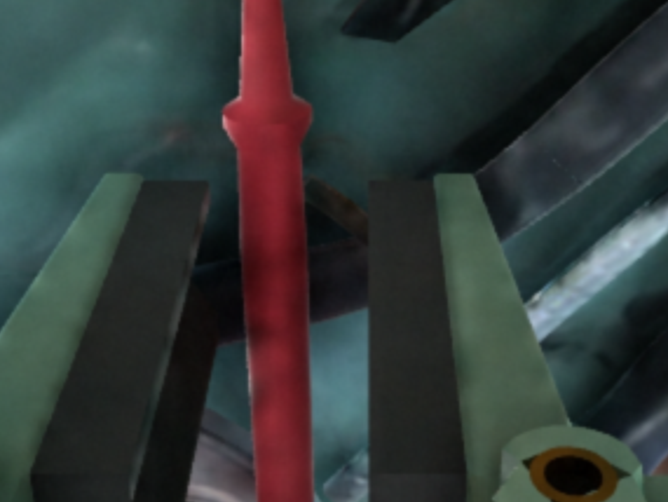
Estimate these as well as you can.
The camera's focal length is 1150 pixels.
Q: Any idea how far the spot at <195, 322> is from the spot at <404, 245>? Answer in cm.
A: About 2.9 cm.
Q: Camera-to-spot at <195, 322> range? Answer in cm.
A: About 13.4 cm.
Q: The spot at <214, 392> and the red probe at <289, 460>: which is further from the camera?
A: The spot at <214, 392>.
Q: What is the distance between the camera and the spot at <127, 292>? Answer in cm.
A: About 11.1 cm.
